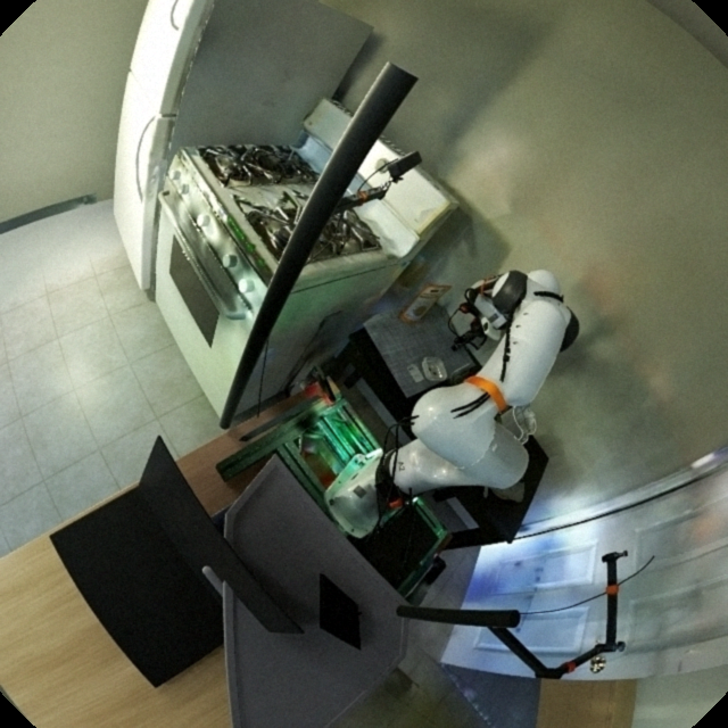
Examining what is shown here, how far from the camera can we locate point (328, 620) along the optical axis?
473 millimetres

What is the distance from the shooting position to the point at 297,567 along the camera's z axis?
531mm

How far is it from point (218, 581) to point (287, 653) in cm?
17.8

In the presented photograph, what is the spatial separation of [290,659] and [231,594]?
0.535ft

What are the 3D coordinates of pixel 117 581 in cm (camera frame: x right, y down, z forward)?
(-47.9, 42.3, 43.4)

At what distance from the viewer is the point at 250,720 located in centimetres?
31.9

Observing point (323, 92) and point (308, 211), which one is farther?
point (323, 92)

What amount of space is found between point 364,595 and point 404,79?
762 millimetres

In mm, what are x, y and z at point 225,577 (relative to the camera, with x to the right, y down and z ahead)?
(-227, 351, 446)

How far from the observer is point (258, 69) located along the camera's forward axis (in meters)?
0.853

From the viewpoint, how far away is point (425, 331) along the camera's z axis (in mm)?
1287

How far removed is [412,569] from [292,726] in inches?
18.94

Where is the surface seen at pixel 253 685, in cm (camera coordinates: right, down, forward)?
(-18.9, 54.7, 36.6)

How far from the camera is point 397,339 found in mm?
1180

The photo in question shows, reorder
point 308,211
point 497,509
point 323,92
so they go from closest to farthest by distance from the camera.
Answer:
point 308,211 < point 497,509 < point 323,92

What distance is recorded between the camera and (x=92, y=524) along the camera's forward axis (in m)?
0.464

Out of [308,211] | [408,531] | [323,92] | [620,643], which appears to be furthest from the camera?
[323,92]

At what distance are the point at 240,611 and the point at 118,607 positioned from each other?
27.0cm

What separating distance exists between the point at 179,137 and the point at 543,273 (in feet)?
4.202

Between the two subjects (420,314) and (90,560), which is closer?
(90,560)

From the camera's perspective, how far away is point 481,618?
1.280 feet

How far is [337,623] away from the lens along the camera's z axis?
0.476m

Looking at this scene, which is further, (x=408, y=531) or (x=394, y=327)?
(x=394, y=327)
